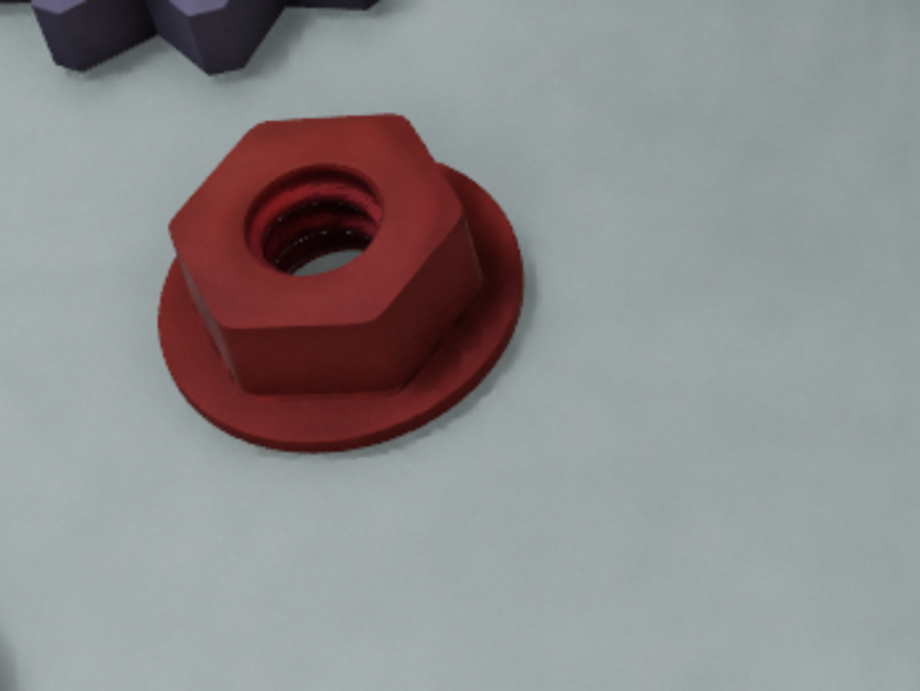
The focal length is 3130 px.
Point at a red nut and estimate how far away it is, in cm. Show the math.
Location: (316, 348)
Edge pixels: (213, 424), (446, 165)
Apparent size = √((446 − 213)² + (424 − 165)²) = 348 px
Actual size ≈ 3.0 cm
Distance from the camera = focal length × actual size ÷ apparent size = 3130 × 3.0 ÷ 348 = 27.0 cm
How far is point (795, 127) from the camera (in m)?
0.282
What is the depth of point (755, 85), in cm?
28.6
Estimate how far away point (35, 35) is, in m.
0.314
